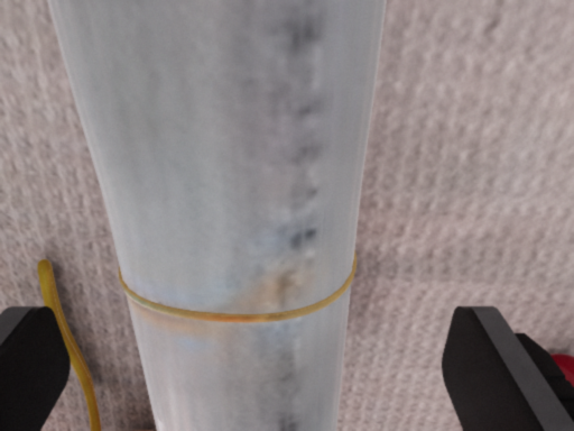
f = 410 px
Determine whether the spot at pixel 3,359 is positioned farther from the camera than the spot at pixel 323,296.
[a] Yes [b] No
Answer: [b] No
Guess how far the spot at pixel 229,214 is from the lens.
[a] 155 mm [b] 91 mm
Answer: [b] 91 mm
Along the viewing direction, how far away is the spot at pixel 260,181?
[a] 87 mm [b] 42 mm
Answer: [a] 87 mm
